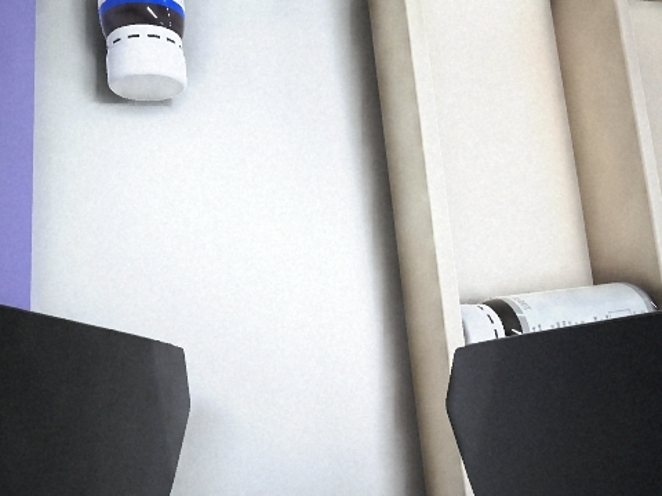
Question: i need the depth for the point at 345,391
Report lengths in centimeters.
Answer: approx. 17.9 centimeters

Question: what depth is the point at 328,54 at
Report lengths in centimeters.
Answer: approx. 19.0 centimeters

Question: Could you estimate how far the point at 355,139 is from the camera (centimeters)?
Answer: approx. 19.1 centimeters

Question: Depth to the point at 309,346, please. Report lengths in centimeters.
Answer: approx. 17.7 centimeters

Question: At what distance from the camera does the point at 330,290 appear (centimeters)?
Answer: approx. 18.1 centimeters

